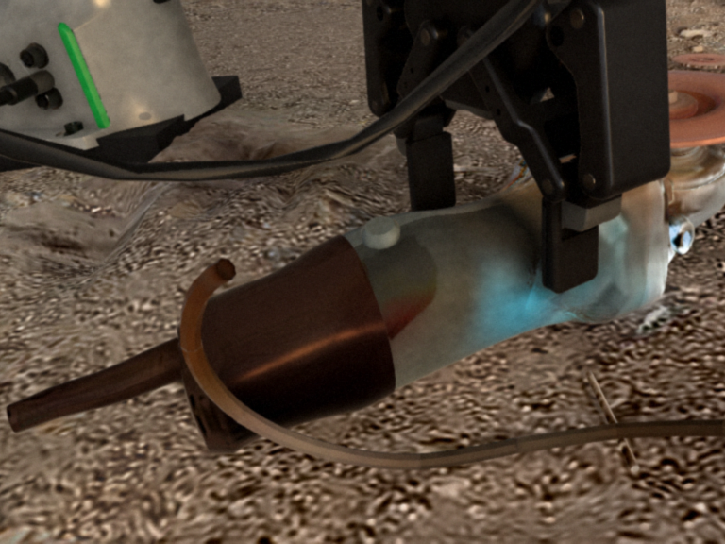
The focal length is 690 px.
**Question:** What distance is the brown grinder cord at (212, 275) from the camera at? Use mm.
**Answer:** ~174 mm

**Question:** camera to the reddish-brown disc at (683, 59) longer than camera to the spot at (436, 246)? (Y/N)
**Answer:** Y

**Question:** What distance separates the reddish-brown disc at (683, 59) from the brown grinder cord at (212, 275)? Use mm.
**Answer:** ~642 mm

